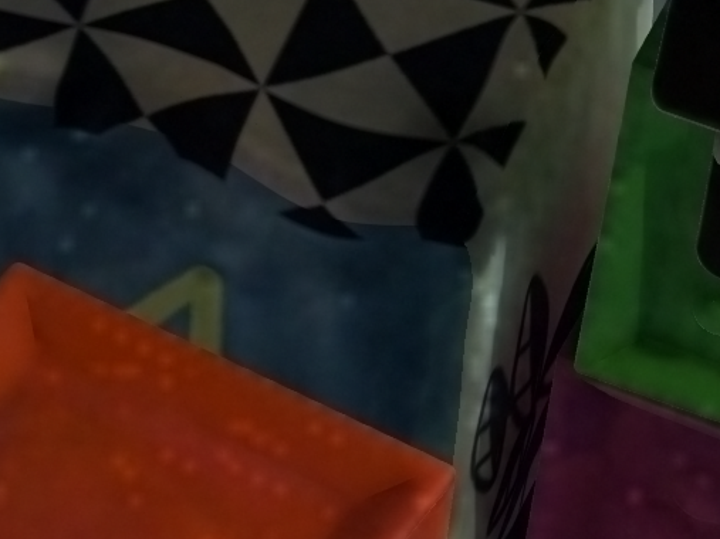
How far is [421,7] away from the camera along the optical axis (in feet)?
2.248

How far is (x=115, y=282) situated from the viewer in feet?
2.238

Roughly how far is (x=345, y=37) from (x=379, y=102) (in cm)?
1.2

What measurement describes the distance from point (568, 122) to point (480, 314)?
0.035m

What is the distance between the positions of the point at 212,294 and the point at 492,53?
0.046 m

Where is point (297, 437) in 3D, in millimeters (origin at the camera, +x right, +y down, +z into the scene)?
(-6, 17, 565)

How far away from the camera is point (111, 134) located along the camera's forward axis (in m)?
0.669

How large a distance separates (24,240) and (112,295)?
13mm

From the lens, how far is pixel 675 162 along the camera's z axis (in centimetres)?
65.5

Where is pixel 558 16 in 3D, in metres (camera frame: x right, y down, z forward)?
(0.025, -0.032, 0.688)

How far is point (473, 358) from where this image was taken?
2.225ft

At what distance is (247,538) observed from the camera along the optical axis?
557 millimetres

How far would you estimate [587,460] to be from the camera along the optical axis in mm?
697

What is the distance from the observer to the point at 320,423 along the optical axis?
56.5cm

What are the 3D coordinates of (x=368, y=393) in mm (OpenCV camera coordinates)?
(1, 15, 679)

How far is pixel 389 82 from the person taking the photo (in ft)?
2.215
